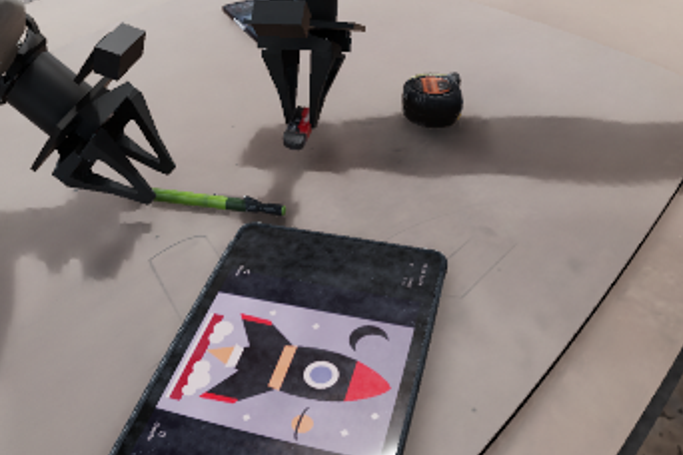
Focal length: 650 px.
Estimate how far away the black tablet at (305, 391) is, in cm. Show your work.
Actual span ≈ 16.7 cm
Edges: (164, 355), (411, 419)
Span in pixels = √((411 − 164)² + (419 − 355)²) = 255 px
Depth = focal length × actual span / span in pixels = 650 × 16.7 / 255 = 42.6 cm
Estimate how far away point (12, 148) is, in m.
0.68
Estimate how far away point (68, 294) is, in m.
0.50
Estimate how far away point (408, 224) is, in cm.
52.9
